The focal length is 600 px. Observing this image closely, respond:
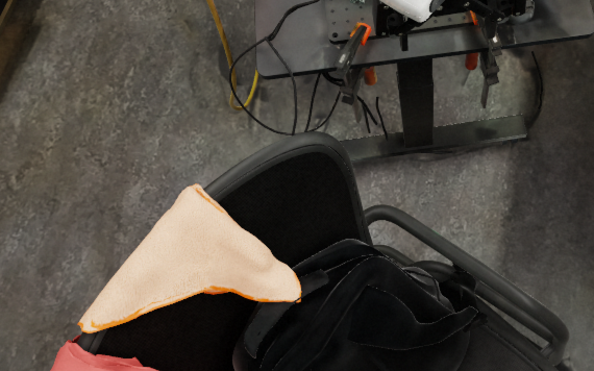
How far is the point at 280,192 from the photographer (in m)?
0.832

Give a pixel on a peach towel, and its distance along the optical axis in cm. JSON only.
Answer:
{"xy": [222, 257], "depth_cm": 78.8}

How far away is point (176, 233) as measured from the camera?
2.521 feet

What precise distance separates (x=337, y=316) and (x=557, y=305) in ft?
3.154

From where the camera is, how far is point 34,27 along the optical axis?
2.169m

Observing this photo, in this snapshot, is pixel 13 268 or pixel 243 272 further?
pixel 13 268

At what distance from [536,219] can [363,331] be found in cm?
95.2

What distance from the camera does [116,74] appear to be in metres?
2.042

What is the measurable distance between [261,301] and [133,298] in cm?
15.4

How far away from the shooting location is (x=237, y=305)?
2.863 feet

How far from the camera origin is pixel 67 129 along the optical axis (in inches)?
79.27

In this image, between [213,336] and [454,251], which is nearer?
[213,336]

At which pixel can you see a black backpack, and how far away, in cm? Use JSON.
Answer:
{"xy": [384, 370], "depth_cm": 95.6}

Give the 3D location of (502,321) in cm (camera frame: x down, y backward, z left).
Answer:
(25.4, -110.4, -38.4)

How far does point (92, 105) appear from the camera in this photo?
2023 mm

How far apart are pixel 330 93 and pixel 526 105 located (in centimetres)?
59.8

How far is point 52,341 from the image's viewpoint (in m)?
1.808

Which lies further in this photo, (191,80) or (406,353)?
(191,80)

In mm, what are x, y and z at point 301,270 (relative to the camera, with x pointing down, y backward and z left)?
(115, -848, -9)
